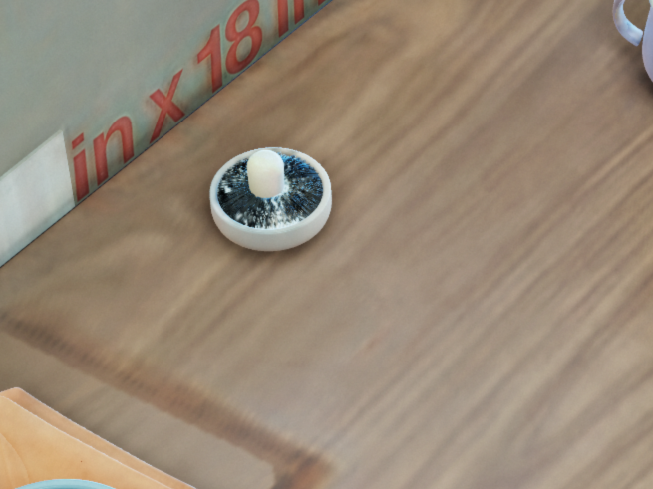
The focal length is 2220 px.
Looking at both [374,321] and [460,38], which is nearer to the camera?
[374,321]

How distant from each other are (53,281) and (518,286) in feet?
0.566

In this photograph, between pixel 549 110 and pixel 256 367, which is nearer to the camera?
pixel 256 367

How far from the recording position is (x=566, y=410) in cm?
77.5

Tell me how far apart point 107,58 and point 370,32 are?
0.433ft

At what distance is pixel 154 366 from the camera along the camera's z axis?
79.6 cm

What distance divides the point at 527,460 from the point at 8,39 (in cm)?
23.3

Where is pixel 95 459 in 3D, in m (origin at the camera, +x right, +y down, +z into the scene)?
(-0.079, 0.073, 0.757)

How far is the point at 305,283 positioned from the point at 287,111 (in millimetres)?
93

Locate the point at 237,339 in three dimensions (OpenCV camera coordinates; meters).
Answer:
(-0.032, 0.034, 0.803)

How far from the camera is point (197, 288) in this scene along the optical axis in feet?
2.694

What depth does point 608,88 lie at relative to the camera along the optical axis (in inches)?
34.88

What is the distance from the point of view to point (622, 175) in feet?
2.796

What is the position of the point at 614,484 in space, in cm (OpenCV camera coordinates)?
(9.8, 8.2, 75.3)

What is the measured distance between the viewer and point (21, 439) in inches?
30.01

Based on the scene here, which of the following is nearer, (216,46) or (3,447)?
(3,447)

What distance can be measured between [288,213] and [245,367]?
67mm

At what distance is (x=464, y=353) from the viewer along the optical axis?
0.795 m

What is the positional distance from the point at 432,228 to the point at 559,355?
7.7cm

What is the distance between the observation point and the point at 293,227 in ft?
2.704

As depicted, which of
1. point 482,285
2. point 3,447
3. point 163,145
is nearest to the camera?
point 3,447

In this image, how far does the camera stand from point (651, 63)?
86.8cm

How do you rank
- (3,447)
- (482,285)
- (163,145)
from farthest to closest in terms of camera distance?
1. (163,145)
2. (482,285)
3. (3,447)
